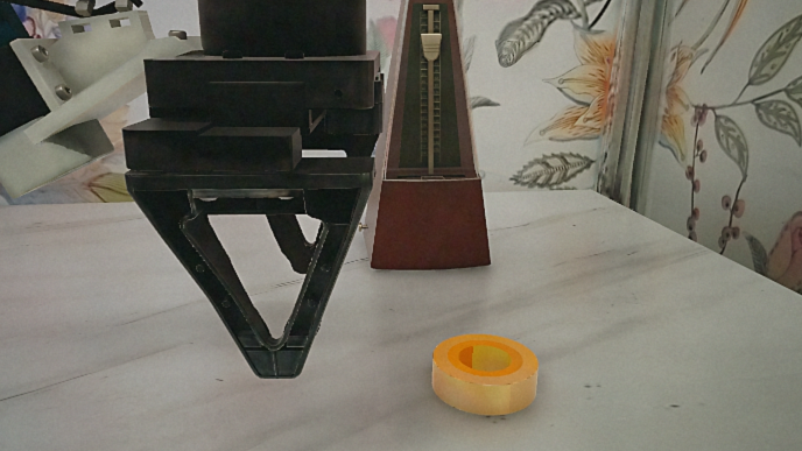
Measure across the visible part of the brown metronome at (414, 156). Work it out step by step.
Actual span ~ 19.2 cm
Edges: (398, 17), (427, 270)
Apparent span = sqrt((427 - 398)**2 + (270 - 17)**2) = 255 px
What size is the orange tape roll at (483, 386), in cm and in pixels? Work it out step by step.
Actual span ~ 4.9 cm
Edges: (432, 374), (537, 374)
Apparent span = 537 - 432 = 105 px
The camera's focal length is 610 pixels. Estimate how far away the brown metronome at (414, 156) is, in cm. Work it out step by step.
Distance = focal length * actual span / apparent span = 610 * 19.2 / 255 = 45.9 cm
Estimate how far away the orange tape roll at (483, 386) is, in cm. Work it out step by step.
Distance = focal length * actual span / apparent span = 610 * 4.9 / 105 = 28.5 cm
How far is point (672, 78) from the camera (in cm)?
68.3
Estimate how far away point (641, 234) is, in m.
0.55
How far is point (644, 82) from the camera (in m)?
0.71
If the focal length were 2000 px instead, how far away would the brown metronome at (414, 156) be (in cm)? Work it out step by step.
Distance = focal length * actual span / apparent span = 2000 * 19.2 / 255 = 150.6 cm
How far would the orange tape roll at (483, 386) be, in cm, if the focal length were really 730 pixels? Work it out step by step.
Distance = focal length * actual span / apparent span = 730 * 4.9 / 105 = 34.1 cm
